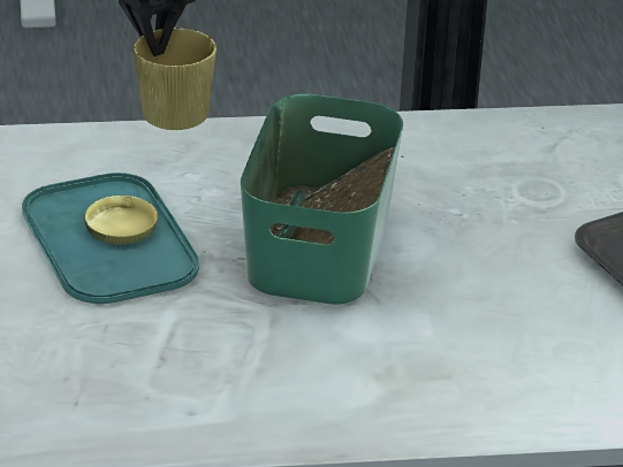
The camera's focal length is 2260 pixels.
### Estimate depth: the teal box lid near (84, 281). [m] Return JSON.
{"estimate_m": 2.7}

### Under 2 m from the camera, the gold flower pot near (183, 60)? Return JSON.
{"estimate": false}

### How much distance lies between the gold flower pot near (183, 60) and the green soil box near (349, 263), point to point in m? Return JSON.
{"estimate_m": 0.3}

